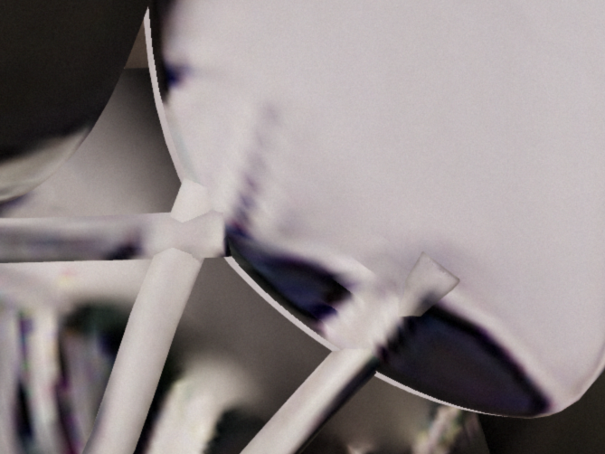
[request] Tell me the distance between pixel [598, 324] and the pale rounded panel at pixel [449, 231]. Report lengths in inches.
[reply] About 2.1 inches.
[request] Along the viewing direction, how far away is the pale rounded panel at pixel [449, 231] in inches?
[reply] About 11.7 inches.
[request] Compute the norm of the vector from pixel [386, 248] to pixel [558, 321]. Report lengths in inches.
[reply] About 2.2 inches.
